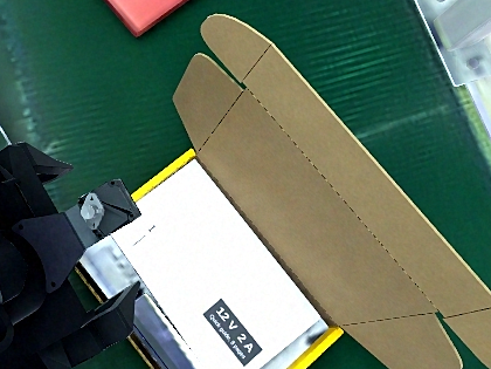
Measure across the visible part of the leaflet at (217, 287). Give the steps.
Actual span ≈ 17.2 cm
Edges: (144, 196), (273, 357)
Span in the image = √((273 − 144)² + (357 − 196)²) = 206 px
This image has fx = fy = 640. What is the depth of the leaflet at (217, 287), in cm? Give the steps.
Depth = focal length × actual span ÷ span in the image = 640 × 17.2 ÷ 206 = 53.4 cm
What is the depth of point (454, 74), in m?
0.659
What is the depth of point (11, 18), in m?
0.631
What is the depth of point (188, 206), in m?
0.555
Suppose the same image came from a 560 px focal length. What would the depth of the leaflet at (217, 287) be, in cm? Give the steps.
Depth = focal length × actual span ÷ span in the image = 560 × 17.2 ÷ 206 = 46.8 cm
